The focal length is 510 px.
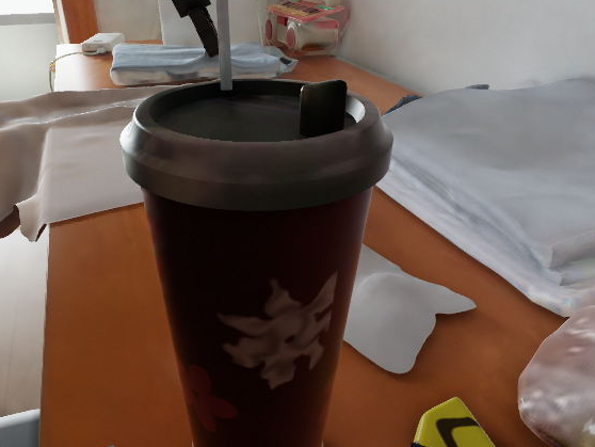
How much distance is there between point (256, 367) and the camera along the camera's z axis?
177 millimetres

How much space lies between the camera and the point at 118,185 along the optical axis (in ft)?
1.737

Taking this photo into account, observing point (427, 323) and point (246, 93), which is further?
point (427, 323)

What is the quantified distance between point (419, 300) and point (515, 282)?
0.272ft

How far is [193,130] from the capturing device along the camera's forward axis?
161 millimetres

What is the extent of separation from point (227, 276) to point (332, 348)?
0.195 ft

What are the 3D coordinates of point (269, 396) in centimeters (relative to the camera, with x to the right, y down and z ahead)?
(-1.1, 6.5, 18.6)

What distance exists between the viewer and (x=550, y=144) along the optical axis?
0.572 meters

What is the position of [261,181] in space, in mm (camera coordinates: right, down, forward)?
(-10, -11, 135)

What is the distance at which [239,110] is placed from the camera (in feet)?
0.593

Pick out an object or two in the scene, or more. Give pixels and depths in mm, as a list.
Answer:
- toy [309, 25]: 1111 mm

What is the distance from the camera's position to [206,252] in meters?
0.153

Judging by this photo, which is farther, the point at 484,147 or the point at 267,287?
the point at 484,147

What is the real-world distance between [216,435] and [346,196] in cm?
12.1

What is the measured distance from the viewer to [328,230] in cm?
15.6

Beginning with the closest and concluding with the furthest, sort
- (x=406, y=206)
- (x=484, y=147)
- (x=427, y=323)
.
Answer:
(x=427, y=323), (x=406, y=206), (x=484, y=147)

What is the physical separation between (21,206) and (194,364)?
41.0cm

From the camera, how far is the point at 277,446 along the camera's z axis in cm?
20.4
